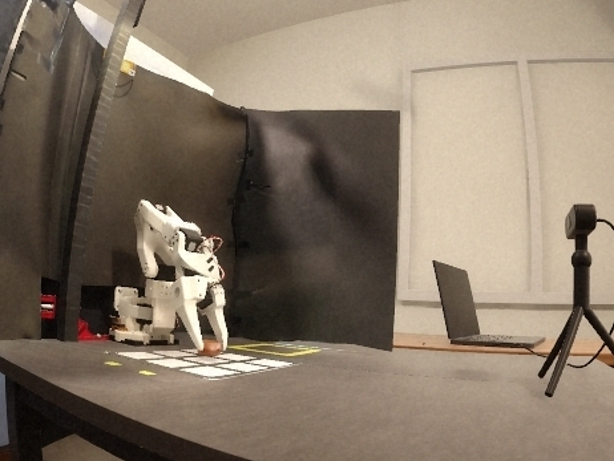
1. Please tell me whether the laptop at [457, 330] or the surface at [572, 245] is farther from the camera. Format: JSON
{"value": "surface at [572, 245]"}
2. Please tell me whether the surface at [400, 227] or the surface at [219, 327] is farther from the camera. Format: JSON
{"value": "surface at [400, 227]"}
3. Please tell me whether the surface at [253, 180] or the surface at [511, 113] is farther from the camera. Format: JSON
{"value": "surface at [511, 113]"}
